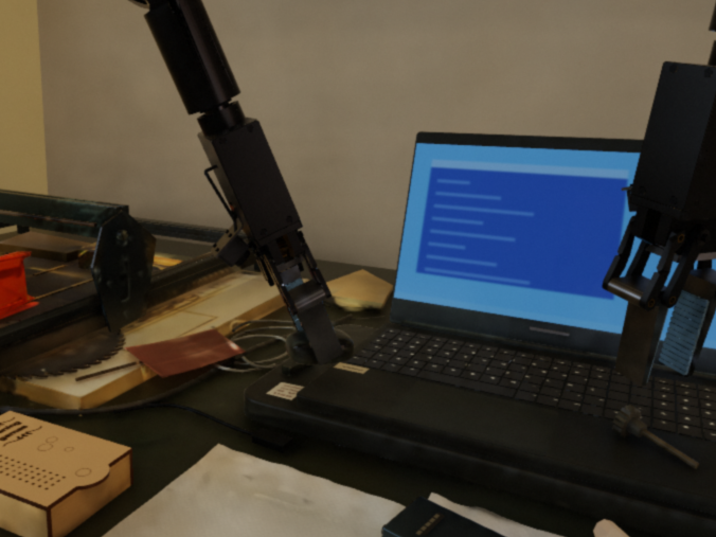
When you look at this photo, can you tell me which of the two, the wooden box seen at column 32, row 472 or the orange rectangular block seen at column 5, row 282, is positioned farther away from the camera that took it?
The orange rectangular block

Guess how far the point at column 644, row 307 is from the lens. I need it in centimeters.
45.2 centimeters

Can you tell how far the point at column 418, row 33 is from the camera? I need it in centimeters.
108.1 centimeters

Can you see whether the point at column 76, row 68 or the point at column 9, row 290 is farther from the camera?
The point at column 76, row 68

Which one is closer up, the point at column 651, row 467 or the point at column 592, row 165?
The point at column 651, row 467

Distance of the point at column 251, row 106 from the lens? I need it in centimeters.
122.4 centimeters

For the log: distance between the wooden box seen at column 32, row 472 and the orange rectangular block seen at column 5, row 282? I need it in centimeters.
42.1 centimeters

